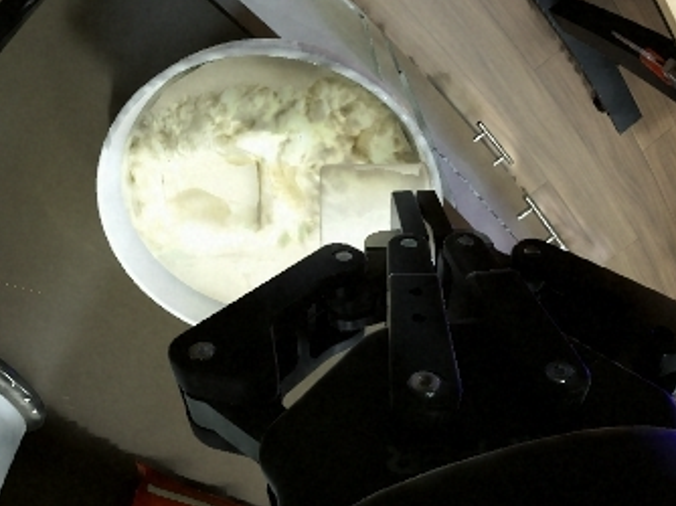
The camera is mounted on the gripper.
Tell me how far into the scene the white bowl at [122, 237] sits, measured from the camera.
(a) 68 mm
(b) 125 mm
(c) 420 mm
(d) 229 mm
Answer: (d)
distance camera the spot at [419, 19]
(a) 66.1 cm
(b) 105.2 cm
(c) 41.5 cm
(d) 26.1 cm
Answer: (b)
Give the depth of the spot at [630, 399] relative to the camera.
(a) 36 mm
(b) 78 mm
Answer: (b)
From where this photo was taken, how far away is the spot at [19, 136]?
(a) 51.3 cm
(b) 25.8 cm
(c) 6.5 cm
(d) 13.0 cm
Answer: (b)
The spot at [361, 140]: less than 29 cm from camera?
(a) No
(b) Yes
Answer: (b)
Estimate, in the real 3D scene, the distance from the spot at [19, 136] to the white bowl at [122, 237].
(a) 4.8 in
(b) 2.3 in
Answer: (a)
